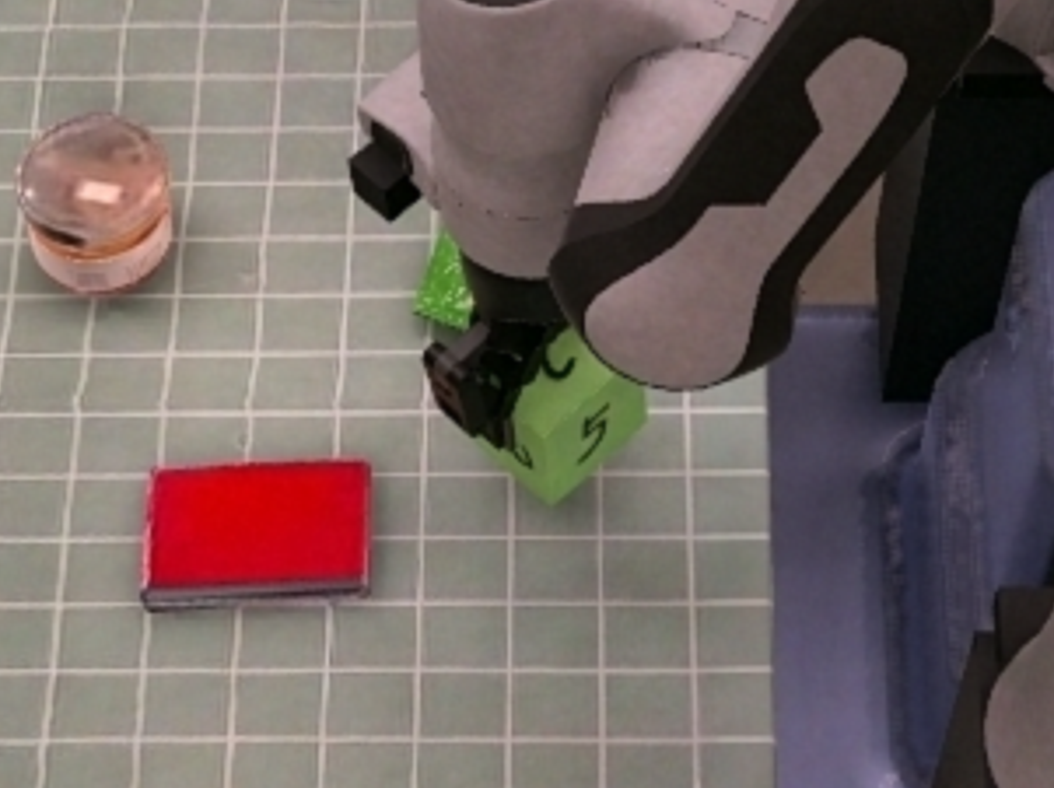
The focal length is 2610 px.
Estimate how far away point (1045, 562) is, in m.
1.462
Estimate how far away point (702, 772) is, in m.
1.322
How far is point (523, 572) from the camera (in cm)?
137.3
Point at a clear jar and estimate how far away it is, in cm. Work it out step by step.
Location: (103, 267)
Endpoints: (39, 266), (171, 242)
Apparent size = √((171 - 39)² + (266 - 242)²) = 134 px
Real size ≈ 7.3 cm
Depth = focal length × real size / apparent size = 2610 × 7.3 / 134 = 142.2 cm
